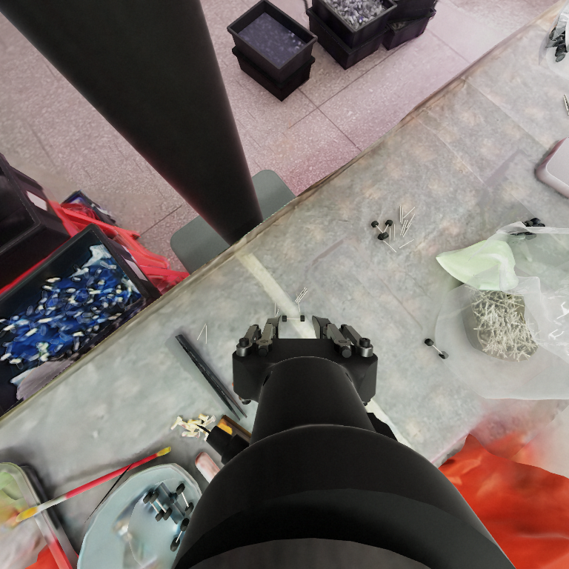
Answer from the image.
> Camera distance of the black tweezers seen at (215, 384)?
Around 23.5cm.
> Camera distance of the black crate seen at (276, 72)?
Around 102.5cm.
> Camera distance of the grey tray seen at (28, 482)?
Around 20.8cm.
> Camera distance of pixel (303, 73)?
Around 112.3cm.
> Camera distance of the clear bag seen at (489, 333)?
Around 16.7cm.
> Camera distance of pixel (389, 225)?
Around 25.4cm.
